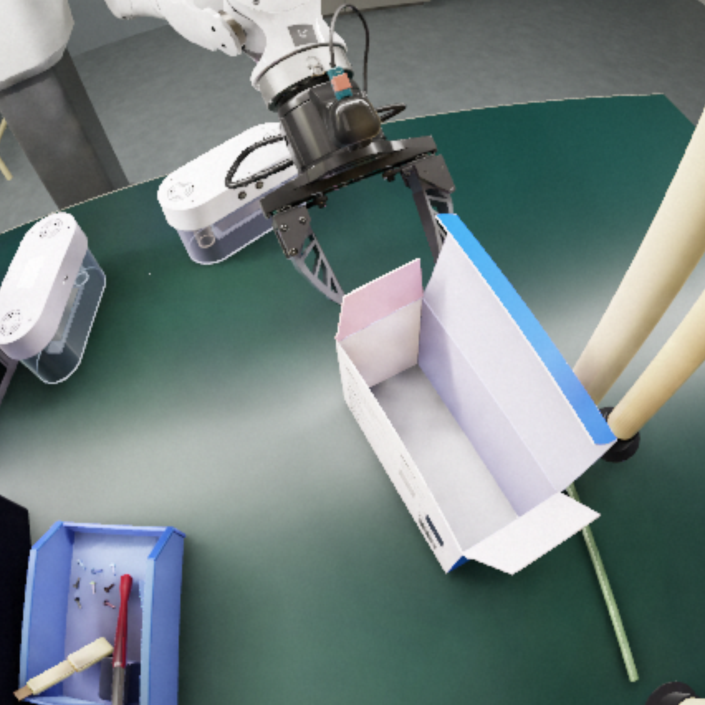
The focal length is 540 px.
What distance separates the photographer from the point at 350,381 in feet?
1.32

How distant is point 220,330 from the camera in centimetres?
51.4

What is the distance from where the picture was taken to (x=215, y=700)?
0.34 metres

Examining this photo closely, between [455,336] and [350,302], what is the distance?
79mm

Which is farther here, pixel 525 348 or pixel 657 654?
pixel 657 654

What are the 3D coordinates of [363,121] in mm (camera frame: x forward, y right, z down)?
(336, 7, -153)

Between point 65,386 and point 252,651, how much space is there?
31.8 cm

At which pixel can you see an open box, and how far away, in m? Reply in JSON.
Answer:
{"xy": [441, 424], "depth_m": 0.448}

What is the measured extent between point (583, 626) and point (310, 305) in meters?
0.38

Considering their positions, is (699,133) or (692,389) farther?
(692,389)

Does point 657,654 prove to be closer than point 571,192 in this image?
Yes

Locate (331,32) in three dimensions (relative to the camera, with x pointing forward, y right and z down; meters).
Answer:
(0.321, -0.014, -0.216)

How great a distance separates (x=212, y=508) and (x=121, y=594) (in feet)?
0.35

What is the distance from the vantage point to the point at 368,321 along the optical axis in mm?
381

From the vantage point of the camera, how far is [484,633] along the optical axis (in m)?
0.36

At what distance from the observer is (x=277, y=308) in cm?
52.2

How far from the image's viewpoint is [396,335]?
41.9cm

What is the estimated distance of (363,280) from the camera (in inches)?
20.96
